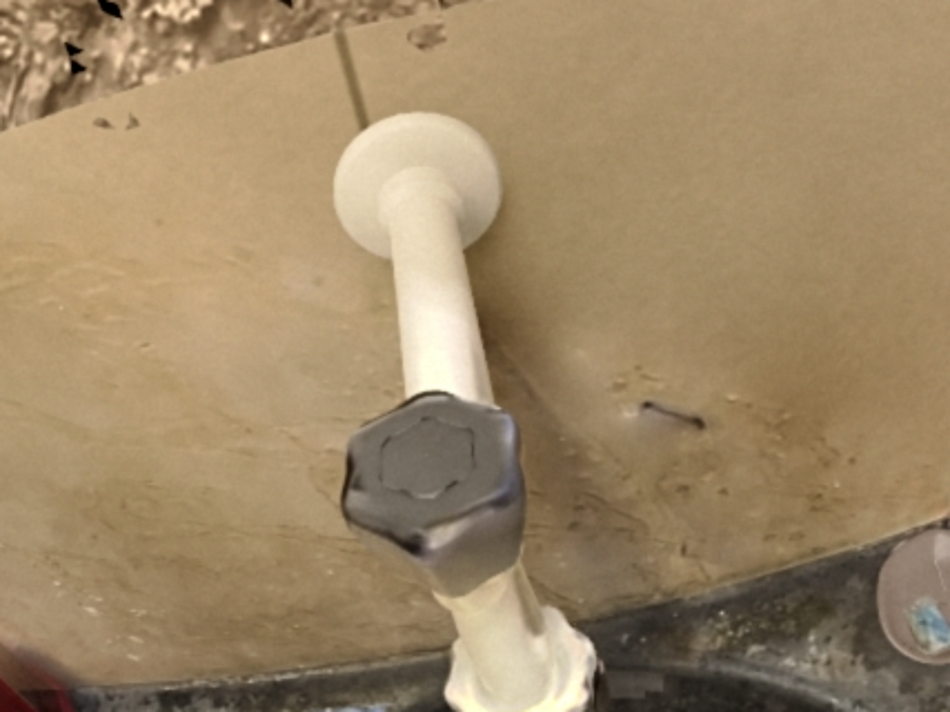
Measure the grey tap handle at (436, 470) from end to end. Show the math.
Real span ≈ 3.2 cm
Endpoints: (422, 584), (446, 392)
Span in the image = √((446 − 422)² + (584 − 392)²) = 193 px
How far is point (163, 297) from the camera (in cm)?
26.5
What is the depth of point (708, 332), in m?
0.305
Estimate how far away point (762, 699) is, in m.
0.412
